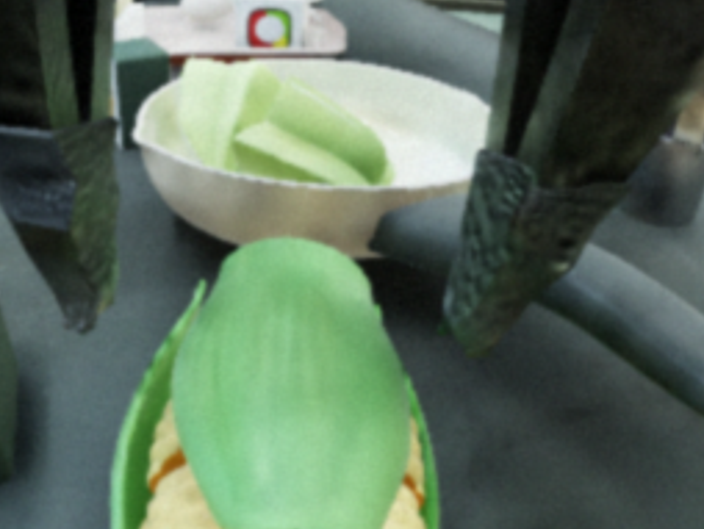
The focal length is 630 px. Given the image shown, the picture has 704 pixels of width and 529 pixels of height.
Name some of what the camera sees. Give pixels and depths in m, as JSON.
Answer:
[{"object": "green toy corn husk", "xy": [264, 350], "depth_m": 0.074}]

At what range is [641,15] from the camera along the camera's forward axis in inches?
2.31

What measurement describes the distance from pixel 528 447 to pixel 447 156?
12.7 cm

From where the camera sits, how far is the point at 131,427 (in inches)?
3.33

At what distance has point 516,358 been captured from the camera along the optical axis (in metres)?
0.149

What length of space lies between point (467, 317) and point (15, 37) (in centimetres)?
6.3

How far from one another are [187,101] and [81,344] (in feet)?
0.294

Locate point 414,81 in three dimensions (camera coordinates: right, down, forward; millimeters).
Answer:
(24, -70, 233)

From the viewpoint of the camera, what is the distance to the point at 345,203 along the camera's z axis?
5.77 inches

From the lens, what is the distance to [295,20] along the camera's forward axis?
12.88 inches

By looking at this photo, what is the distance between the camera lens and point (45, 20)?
0.187 ft

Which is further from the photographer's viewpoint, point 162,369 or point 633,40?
point 162,369

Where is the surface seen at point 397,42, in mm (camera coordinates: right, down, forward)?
(33, -154, 417)

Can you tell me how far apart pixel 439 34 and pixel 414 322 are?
360 millimetres

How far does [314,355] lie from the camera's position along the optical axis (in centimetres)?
7.4

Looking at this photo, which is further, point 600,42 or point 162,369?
point 162,369

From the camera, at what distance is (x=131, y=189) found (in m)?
0.205
